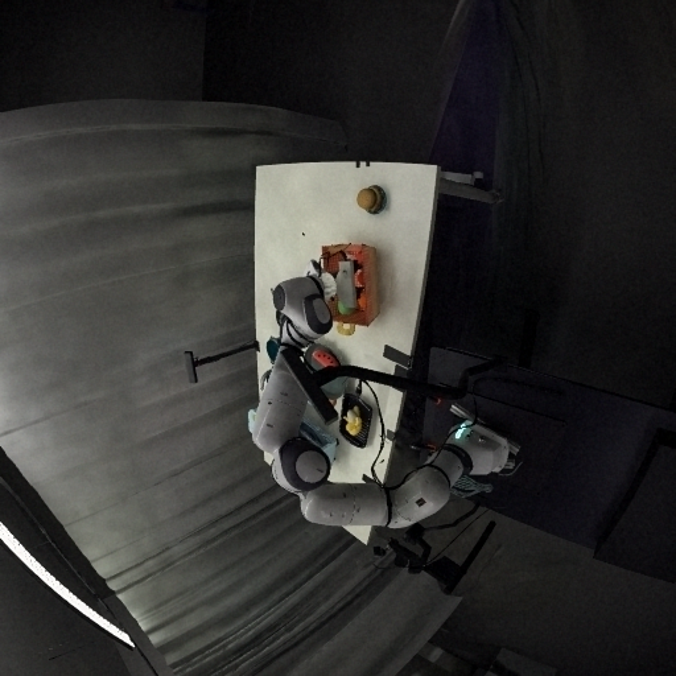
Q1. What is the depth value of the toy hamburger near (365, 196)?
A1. about 0.971 m

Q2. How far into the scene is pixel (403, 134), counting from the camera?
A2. about 1.657 m

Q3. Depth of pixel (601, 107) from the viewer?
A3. about 0.910 m

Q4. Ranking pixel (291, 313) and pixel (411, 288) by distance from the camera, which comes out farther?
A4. pixel (411, 288)

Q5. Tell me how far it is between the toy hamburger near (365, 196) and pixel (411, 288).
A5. about 0.324 m

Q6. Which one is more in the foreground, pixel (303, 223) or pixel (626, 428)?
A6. pixel (626, 428)

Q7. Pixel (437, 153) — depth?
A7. about 1.565 m

